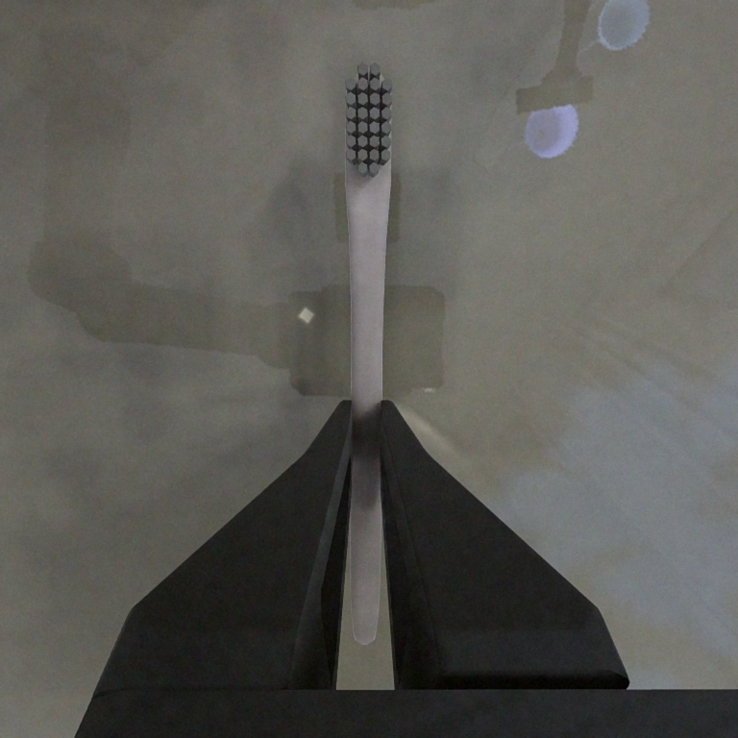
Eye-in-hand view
What is the depth value of the surface at (16, 309)?
a. 14.0 centimetres
b. 7.3 centimetres
c. 2.0 centimetres
d. 3.8 centimetres

a. 14.0 centimetres

For the surface at (450, 171) and the toothbrush at (368, 246), how much farther from the camera is the first?
a. 2.5 centimetres
b. 1.3 centimetres
c. 0.7 centimetres
d. 4.8 centimetres

a. 2.5 centimetres

What's the distance between the surface at (16, 309) and the surface at (695, 117)?
a. 48.4 centimetres
b. 22.4 centimetres

b. 22.4 centimetres

Give the range difference of the surface at (292, 319) relative to the surface at (287, 126).
a. 3.1 centimetres
b. 7.0 centimetres
c. 2.1 centimetres
d. 4.6 centimetres

c. 2.1 centimetres

